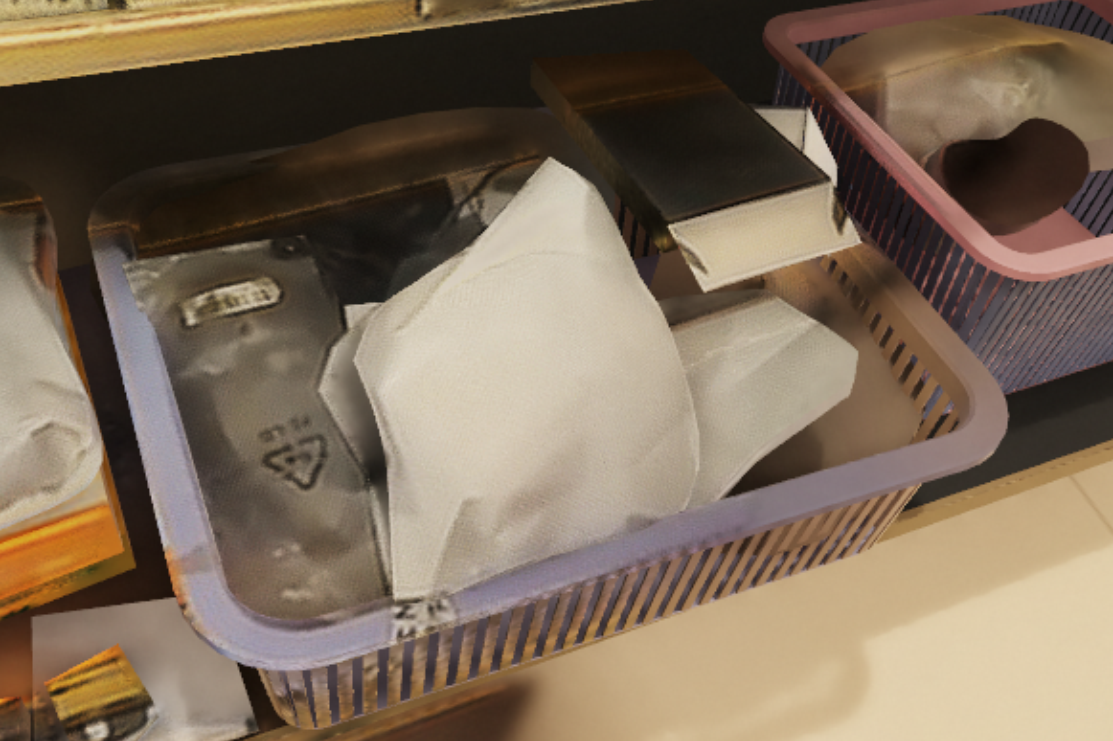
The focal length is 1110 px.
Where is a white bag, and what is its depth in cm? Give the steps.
Position in the image: (529, 449)
Edge pixels: (459, 253), (562, 553)
Span in pixels = √((562 - 459)² + (553 - 253)²) = 317 px
Actual span ≈ 13.3 cm
Distance from the camera = focal length · actual span / span in pixels = 1110 · 13.3 / 317 = 46.6 cm
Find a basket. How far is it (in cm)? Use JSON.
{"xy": [1048, 286], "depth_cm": 60.1}
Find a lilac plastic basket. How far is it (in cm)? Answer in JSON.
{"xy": [301, 684], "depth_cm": 45.7}
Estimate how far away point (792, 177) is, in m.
0.501
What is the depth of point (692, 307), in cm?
52.7
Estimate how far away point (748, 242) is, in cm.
47.7
